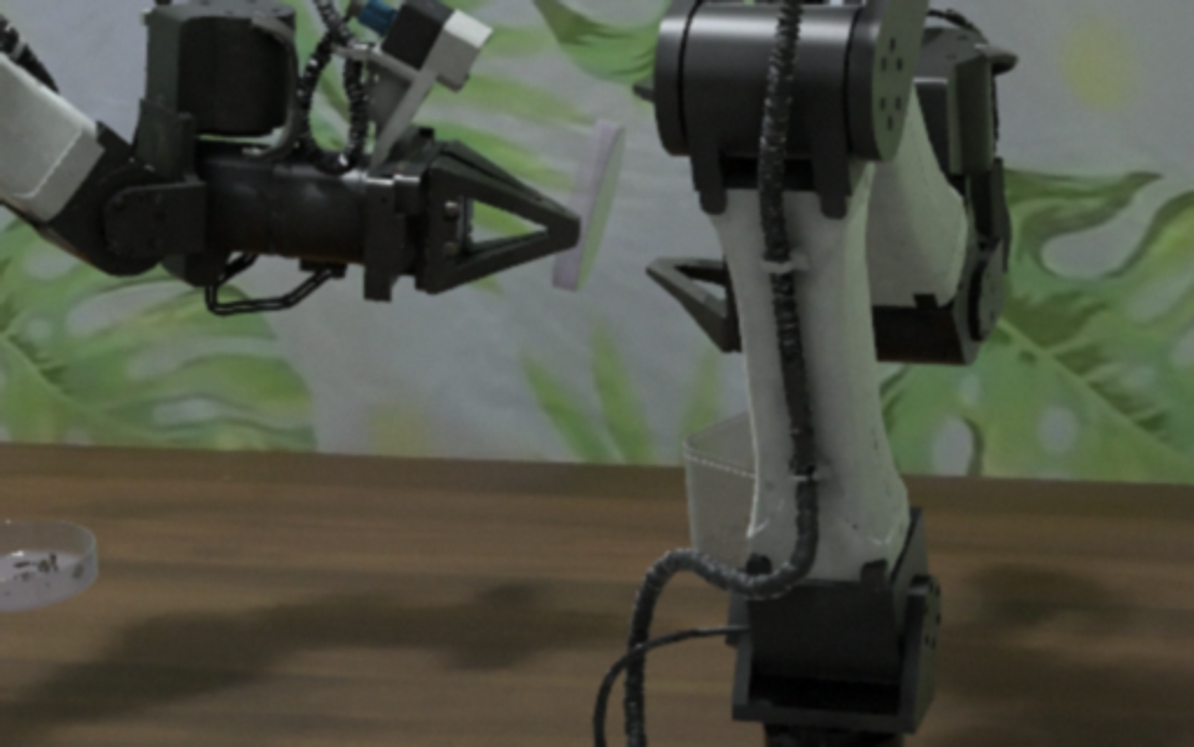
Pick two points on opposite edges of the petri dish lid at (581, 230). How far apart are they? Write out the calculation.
Real size ≈ 9.0 cm
Endpoints: (564, 291), (613, 121)
Apparent size = √((613 − 564)² + (291 − 121)²) = 177 px
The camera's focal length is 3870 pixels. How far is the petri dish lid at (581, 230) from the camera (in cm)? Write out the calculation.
Depth = focal length × real size / apparent size = 3870 × 9.0 / 177 = 196.8 cm
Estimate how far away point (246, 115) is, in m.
1.947
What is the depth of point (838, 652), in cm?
167.9
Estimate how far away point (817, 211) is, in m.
1.563
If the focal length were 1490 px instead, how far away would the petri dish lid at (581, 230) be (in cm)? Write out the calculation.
Depth = focal length × real size / apparent size = 1490 × 9.0 / 177 = 75.8 cm
